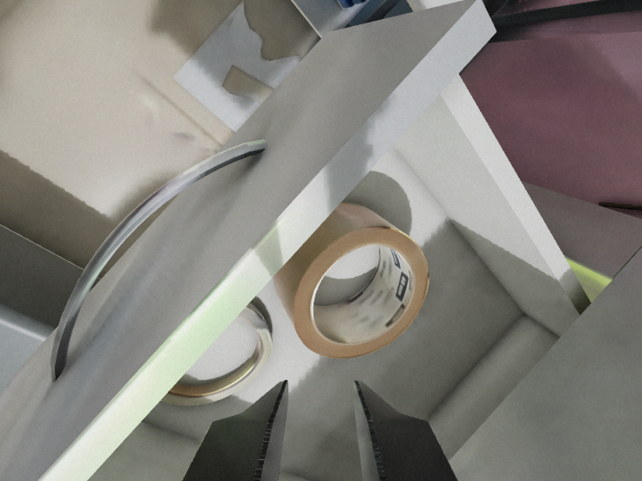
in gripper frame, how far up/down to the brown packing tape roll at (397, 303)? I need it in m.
The TCP, moving up or down in the gripper's own frame to center on the brown packing tape roll at (397, 303), needs to go 0.016 m down.

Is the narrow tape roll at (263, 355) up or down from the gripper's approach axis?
In the tool frame, pointing straight at the narrow tape roll at (263, 355) requires the gripper to move down.

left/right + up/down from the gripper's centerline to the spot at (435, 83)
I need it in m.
Approximately 0.041 m to the right and 0.100 m up.

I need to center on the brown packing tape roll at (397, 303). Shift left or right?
My answer: right.

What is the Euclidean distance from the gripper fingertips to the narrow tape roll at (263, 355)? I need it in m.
Estimated at 0.182 m.

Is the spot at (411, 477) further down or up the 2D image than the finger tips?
The spot at (411, 477) is further down in the 2D image.

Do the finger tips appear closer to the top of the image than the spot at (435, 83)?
No.

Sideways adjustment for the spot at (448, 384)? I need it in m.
Should be 0.137 m to the right.

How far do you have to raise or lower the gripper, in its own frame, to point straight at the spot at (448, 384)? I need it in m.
The up/down move of the end effector in its own frame that lines it up with the spot at (448, 384) is 0.135 m down.

